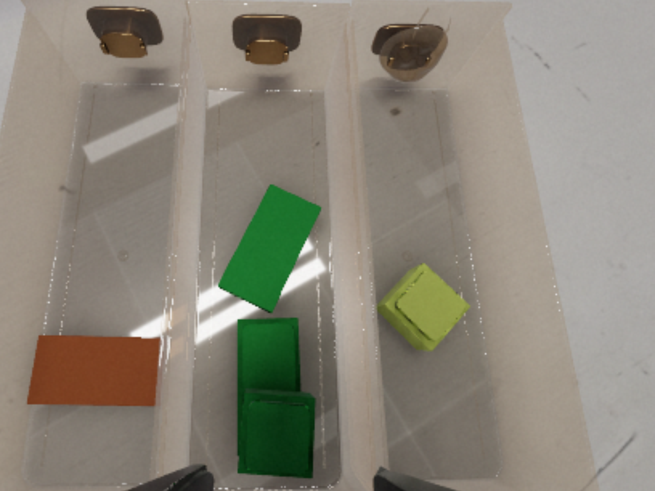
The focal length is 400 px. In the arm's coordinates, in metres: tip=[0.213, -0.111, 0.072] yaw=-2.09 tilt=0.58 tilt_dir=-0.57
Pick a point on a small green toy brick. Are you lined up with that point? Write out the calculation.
Small green toy brick: at (291, 429)
Where the gripper would land: (273, 407)
Offset right in the image ≈ 0.008 m
Offset up in the image ≈ -0.008 m
Image right, in the arm's axes = (cos(yaw), sin(yaw)) = (cos(-2.09), sin(-2.09)) = (-0.496, -0.868)
Image up, in the arm's axes = (-sin(yaw), cos(yaw)) = (0.868, -0.496)
Move = offset right × image right + offset up × image up = 0.008 × (-0.496, -0.868) + (-0.008) × (0.868, -0.496) = (-0.011, -0.003) m
Goal = tip + move = (0.213, -0.111) + (-0.011, -0.003) = (0.202, -0.114) m
Distance to move = √((-0.011)² + (-0.003)²) = 0.011 m
Lined up (within 0.02 m)? 0.011 < 0.02, so yes
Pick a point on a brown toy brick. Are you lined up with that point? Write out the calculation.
Brown toy brick: at (71, 381)
Where the gripper would land: (273, 407)
Offset right in the image ≈ -0.097 m
Offset up in the image ≈ 0.009 m
Image right, in the arm's axes = (cos(yaw), sin(yaw)) = (cos(-2.09), sin(-2.09)) = (-0.496, -0.868)
Image up, in the arm's axes = (-sin(yaw), cos(yaw)) = (0.868, -0.496)
Move = offset right × image right + offset up × image up = -0.097 × (-0.496, -0.868) + 0.009 × (0.868, -0.496) = (0.056, 0.080) m
Goal = tip + move = (0.213, -0.111) + (0.056, 0.080) = (0.269, -0.031) m
Distance to move = √(0.056² + 0.080²) = 0.098 m
Lined up (within 0.02 m)? 0.098 ≥ 0.02, so no
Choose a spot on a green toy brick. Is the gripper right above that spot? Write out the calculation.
Green toy brick: at (286, 230)
Where the gripper would land: (273, 407)
Offset right in the image ≈ 0.008 m
Offset up in the image ≈ 0.086 m
Image right, in the arm's axes = (cos(yaw), sin(yaw)) = (cos(-2.09), sin(-2.09)) = (-0.496, -0.868)
Image up, in the arm's axes = (-sin(yaw), cos(yaw)) = (0.868, -0.496)
Move = offset right × image right + offset up × image up = 0.008 × (-0.496, -0.868) + 0.086 × (0.868, -0.496) = (0.071, -0.050) m
Goal = tip + move = (0.213, -0.111) + (0.071, -0.050) = (0.284, -0.161) m
Distance to move = √(0.071² + (-0.050)²) = 0.087 m
Lined up (within 0.02 m)? 0.087 ≥ 0.02, so no
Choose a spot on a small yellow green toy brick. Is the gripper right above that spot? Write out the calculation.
Small yellow green toy brick: at (431, 310)
Where the gripper would land: (273, 407)
Offset right in the image ≈ 0.079 m
Offset up in the image ≈ 0.043 m
Image right, in the arm's axes = (cos(yaw), sin(yaw)) = (cos(-2.09), sin(-2.09)) = (-0.496, -0.868)
Image up, in the arm's axes = (-sin(yaw), cos(yaw)) = (0.868, -0.496)
Move = offset right × image right + offset up × image up = 0.079 × (-0.496, -0.868) + 0.043 × (0.868, -0.496) = (-0.002, -0.090) m
Goal = tip + move = (0.213, -0.111) + (-0.002, -0.090) = (0.211, -0.201) m
Distance to move = √((-0.002)² + (-0.090)²) = 0.090 m
Lined up (within 0.02 m)? 0.090 ≥ 0.02, so no
